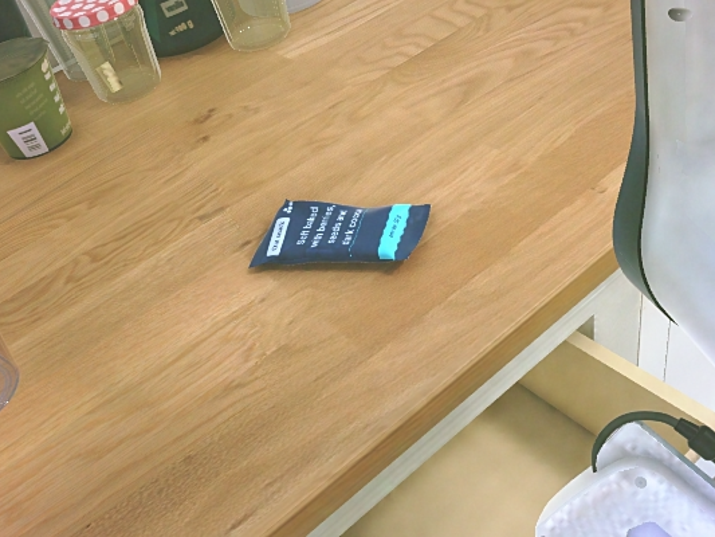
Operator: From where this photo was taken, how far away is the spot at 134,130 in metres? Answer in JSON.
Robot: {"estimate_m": 0.725}
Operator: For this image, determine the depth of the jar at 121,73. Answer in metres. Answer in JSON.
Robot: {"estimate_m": 0.748}
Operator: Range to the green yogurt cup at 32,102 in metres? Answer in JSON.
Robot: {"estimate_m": 0.689}
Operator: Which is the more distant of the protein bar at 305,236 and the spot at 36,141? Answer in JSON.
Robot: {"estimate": "spot at 36,141"}
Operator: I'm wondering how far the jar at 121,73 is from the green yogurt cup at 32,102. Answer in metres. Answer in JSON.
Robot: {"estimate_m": 0.094}
